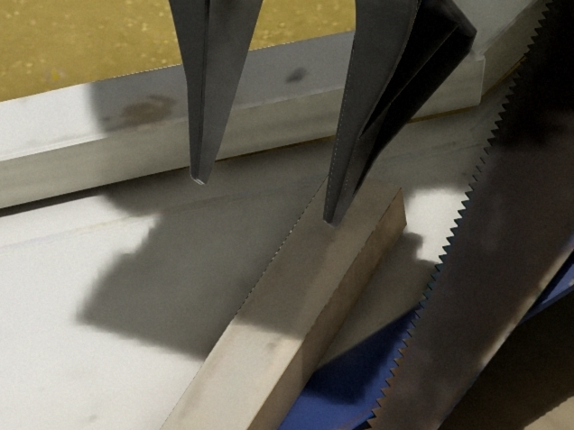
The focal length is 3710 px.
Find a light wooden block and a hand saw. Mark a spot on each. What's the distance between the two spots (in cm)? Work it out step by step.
Light wooden block: at (301, 280), depth: about 128.0 cm
Hand saw: at (456, 318), depth: about 128.3 cm
Difference across the image: about 5.5 cm
Depth difference = 128.3 - 128.0 = 0.3 cm
Total distance = sqrt(difference across the image^2 + depth difference^2) = sqrt(5.5^2 + 0.3^2) = 5.5 cm
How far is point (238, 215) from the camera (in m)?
1.339
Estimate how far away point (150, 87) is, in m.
1.343
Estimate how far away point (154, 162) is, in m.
1.346
